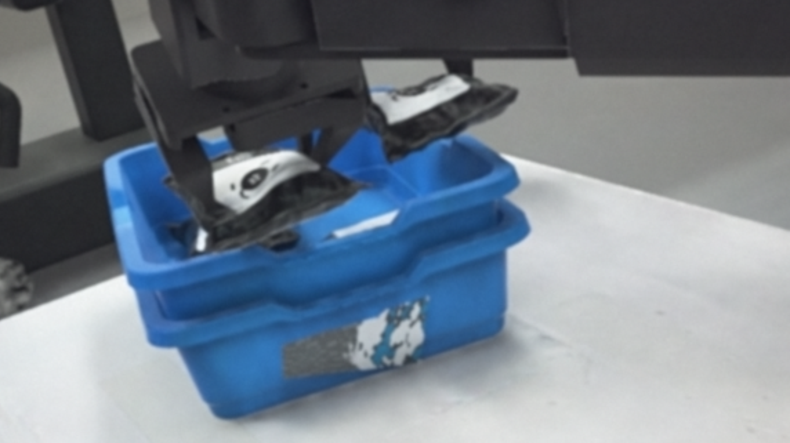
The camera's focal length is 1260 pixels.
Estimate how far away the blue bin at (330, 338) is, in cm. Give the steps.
Real size ≈ 20.1 cm
Opposite edges: (179, 355), (508, 273)
Apparent size = √((508 − 179)² + (355 − 273)²) = 339 px
Distance = focal length × real size ÷ apparent size = 1260 × 20.1 ÷ 339 = 74.7 cm
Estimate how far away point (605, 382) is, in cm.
69.8
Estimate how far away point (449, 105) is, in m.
0.756
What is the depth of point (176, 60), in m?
0.585
